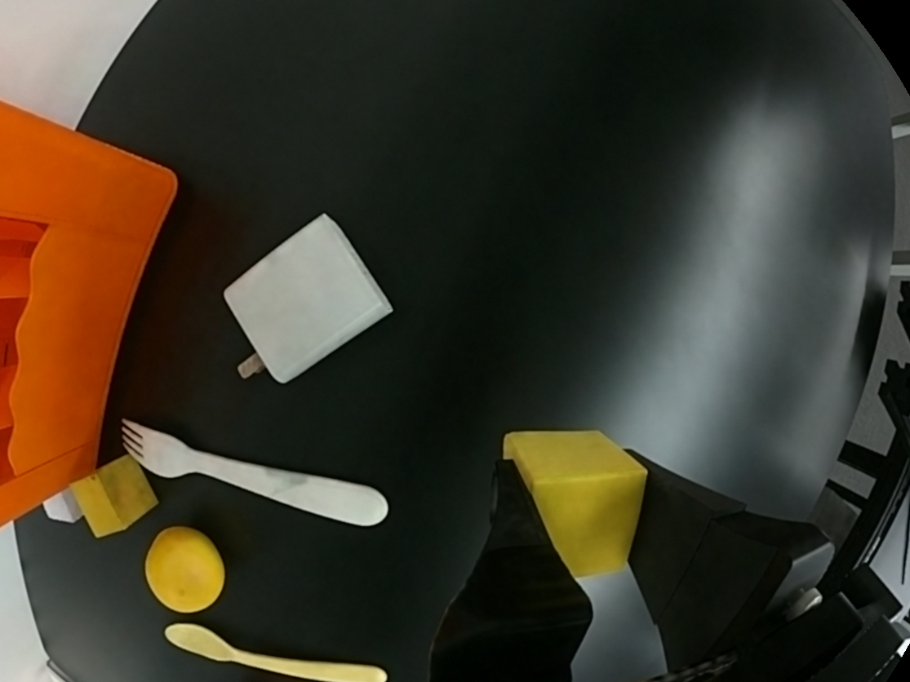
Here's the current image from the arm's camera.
> Estimate depth: the yellow block at x=111, y=502.
[A] 14.7 centimetres
[B] 7.8 centimetres
[C] 27.7 centimetres
[D] 4.2 centimetres
[A] 14.7 centimetres
> Gripper-frame vertical error to the yellow block at x=111, y=502?
[A] 4.3 centimetres up
[B] 4.3 centimetres down
[B] 4.3 centimetres down
> How far away along the pointing direction is the white charger plug at x=324, y=272 from the gripper fingertips?
[A] 2.8 centimetres
[B] 3.9 centimetres
[C] 5.6 centimetres
[B] 3.9 centimetres
